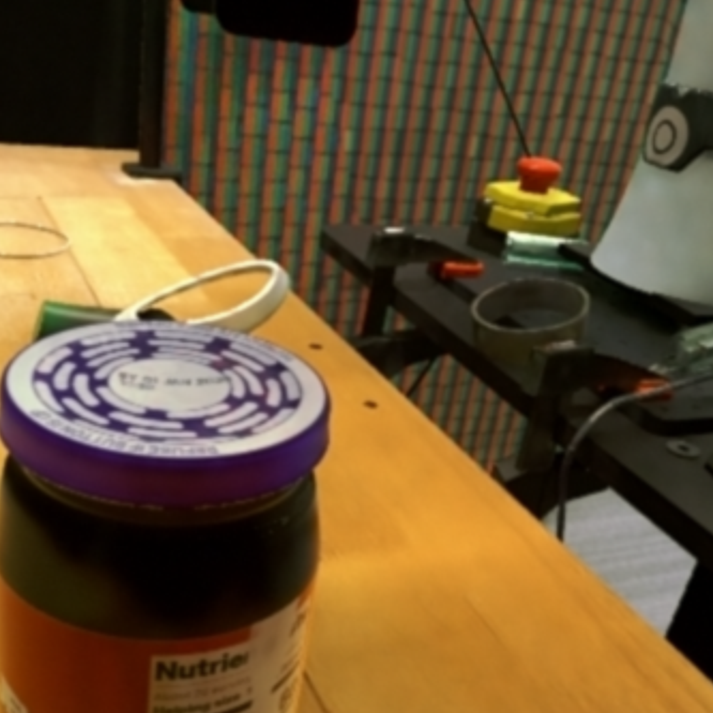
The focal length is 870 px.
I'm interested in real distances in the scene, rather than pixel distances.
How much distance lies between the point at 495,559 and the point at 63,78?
0.930 meters

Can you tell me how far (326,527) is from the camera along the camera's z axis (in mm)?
366

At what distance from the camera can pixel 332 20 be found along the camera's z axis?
0.451 ft

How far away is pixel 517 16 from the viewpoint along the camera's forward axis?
146.0cm

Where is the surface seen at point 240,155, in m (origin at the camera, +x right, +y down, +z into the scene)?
(-0.177, -0.298, 1.338)

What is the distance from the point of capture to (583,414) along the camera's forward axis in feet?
1.829

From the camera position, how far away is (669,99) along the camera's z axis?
26.34 inches

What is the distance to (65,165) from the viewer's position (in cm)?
89.1

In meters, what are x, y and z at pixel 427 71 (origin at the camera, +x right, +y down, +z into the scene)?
(0.105, -0.438, 1.425)

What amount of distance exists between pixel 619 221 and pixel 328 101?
0.754 metres

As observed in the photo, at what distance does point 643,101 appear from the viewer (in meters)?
1.637

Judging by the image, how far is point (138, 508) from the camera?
0.149m

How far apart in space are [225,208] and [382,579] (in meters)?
1.087

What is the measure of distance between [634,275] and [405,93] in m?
0.822

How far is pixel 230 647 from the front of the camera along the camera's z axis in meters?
0.161

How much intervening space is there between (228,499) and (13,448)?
0.133 ft

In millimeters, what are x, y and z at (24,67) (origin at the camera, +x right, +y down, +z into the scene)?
(-396, -340, 1045)
